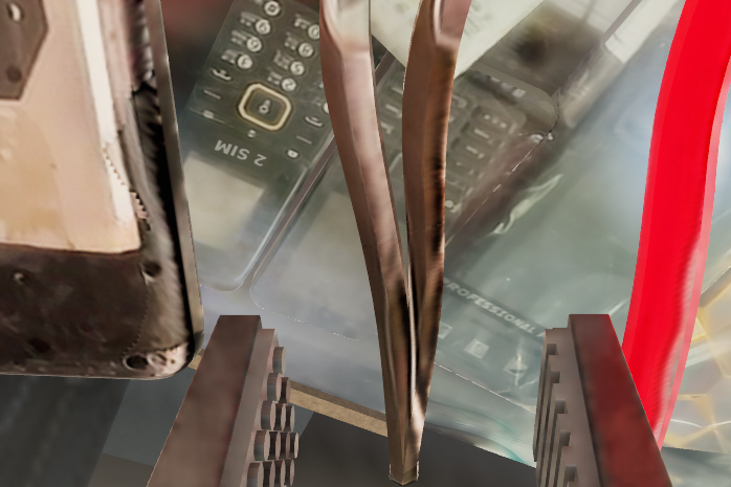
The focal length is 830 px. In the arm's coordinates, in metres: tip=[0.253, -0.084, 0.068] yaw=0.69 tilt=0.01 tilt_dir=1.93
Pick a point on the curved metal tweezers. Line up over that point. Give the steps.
Curved metal tweezers: pixel (424, 86)
Spot straight below the gripper: (417, 293)
Error right in the image ≈ 0.002 m
Error up in the image ≈ 0.034 m
Image right, in the arm's axes = (cos(yaw), sin(yaw)) = (cos(0.69), sin(0.69)) = (0.771, 0.637)
Image up, in the arm's axes = (-sin(yaw), cos(yaw)) = (-0.637, 0.771)
Move = error right × image right + error up × image up = 0.002 × (0.771, 0.637) + 0.034 × (-0.637, 0.771) = (-0.020, 0.027) m
Target = tip + move = (0.253, -0.084) + (-0.020, 0.027) = (0.233, -0.057) m
Distance to move = √((-0.020)² + 0.027²) = 0.034 m
Lined up to begin with (within 0.02 m)? 0.034 ≥ 0.02, so no
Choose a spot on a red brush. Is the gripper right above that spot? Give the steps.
Red brush: pixel (672, 274)
Spot straight below the gripper: (417, 293)
Error right in the image ≈ 0.035 m
Error up in the image ≈ 0.008 m
Image right, in the arm's axes = (cos(yaw), sin(yaw)) = (cos(0.69), sin(0.69)) = (0.771, 0.637)
Image up, in the arm's axes = (-sin(yaw), cos(yaw)) = (-0.637, 0.771)
Move = error right × image right + error up × image up = 0.035 × (0.771, 0.637) + 0.008 × (-0.637, 0.771) = (0.022, 0.028) m
Target = tip + move = (0.253, -0.084) + (0.022, 0.028) = (0.275, -0.056) m
Distance to move = √(0.022² + 0.028²) = 0.036 m
Lined up (within 0.02 m)? 0.036 ≥ 0.02, so no
